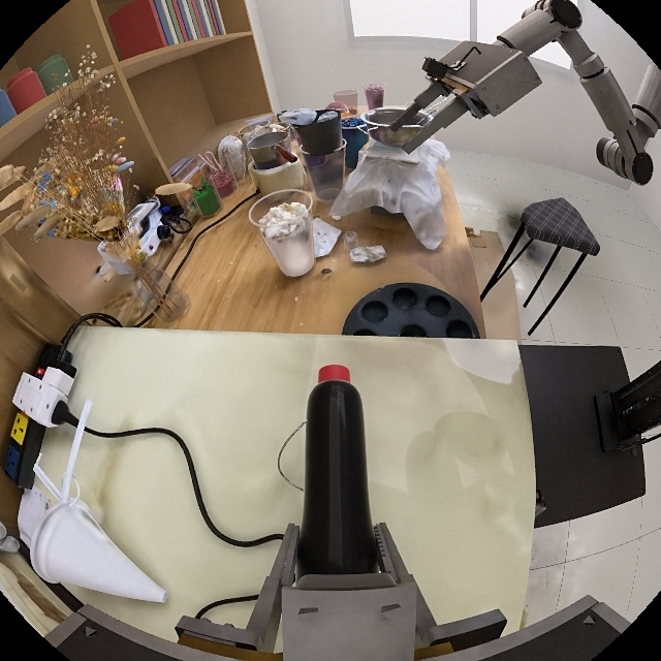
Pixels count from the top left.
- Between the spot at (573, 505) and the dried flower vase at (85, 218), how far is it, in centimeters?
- Around 111.7 centimeters.
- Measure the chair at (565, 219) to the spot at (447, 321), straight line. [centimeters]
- That's roughly 73.7 centimeters.
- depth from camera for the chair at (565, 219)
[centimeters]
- Close to 65.8 centimeters.
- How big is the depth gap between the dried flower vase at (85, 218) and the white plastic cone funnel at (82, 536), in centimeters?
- It's 13.1 centimeters farther away.
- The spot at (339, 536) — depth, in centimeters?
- Its depth is about 11.7 centimeters.
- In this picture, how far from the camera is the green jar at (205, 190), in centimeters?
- Maybe 55.9 centimeters.
